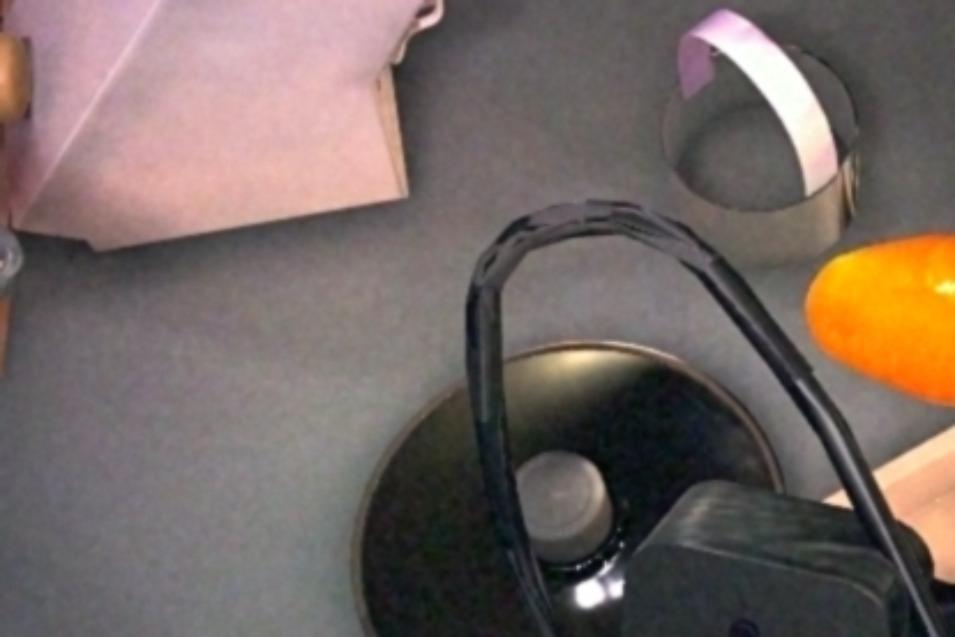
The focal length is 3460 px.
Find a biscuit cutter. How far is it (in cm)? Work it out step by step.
Location: (766, 65)
Edges: (659, 139), (857, 139)
Apparent span = 857 - 659 = 198 px
Physical span: about 5.8 cm
Distance = focal length * physical span / apparent span = 3460 * 5.8 / 198 = 101.4 cm
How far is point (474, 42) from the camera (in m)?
1.020
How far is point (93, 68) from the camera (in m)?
0.928
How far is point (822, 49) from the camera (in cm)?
101.1
